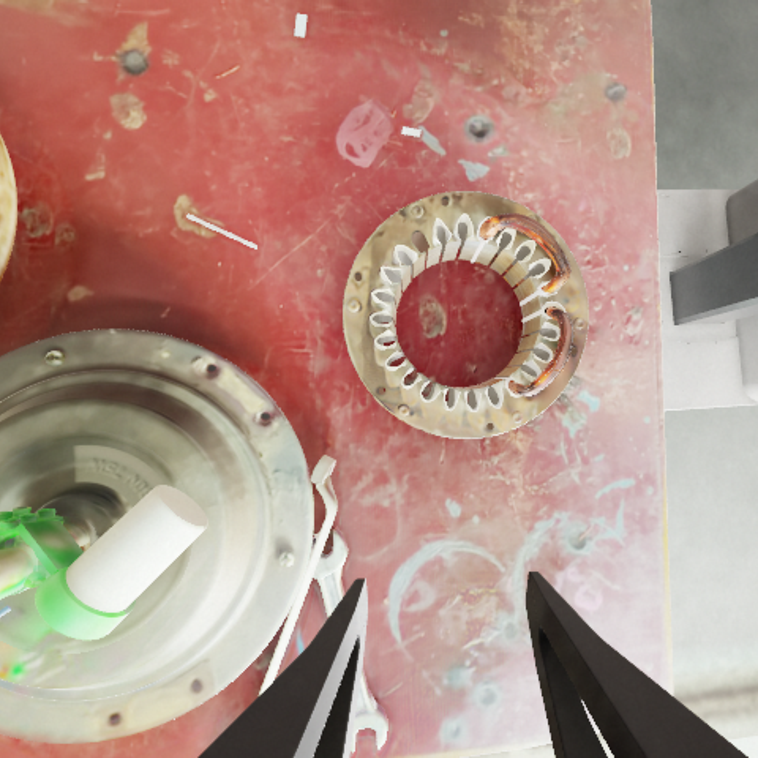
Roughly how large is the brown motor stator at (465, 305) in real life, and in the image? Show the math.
True span ≈ 14.4 cm
Endpoints: (465, 191), (465, 438)
Apparent span = 438 - 191 = 247 px
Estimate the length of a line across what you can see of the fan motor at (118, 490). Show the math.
True span ≈ 20.5 cm
Endpoints: (118, 328), (118, 737)
Apparent span = 737 - 328 = 409 px
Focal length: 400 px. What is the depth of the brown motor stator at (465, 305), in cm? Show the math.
Distance = focal length · true span / apparent span = 400 · 14.4 / 247 = 23.3 cm
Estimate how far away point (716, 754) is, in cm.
6.2
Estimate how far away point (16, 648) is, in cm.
17.6
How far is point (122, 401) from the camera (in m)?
0.19
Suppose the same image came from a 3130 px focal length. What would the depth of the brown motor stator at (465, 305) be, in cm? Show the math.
Distance = focal length · true span / apparent span = 3130 · 14.4 / 247 = 182.5 cm
